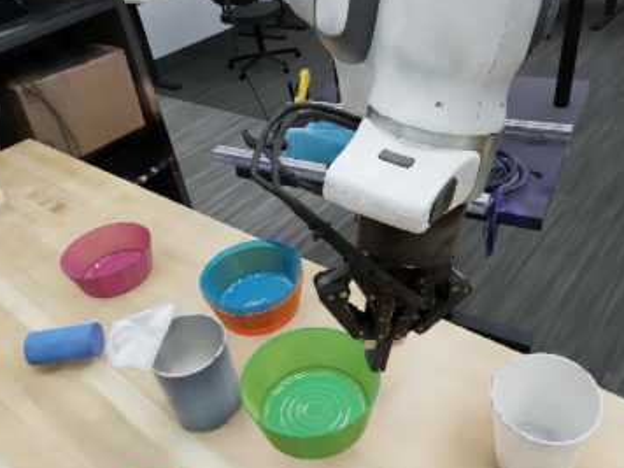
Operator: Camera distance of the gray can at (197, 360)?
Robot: 557 mm.
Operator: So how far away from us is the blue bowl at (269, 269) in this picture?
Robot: 669 mm.
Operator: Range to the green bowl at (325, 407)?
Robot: 473 mm.
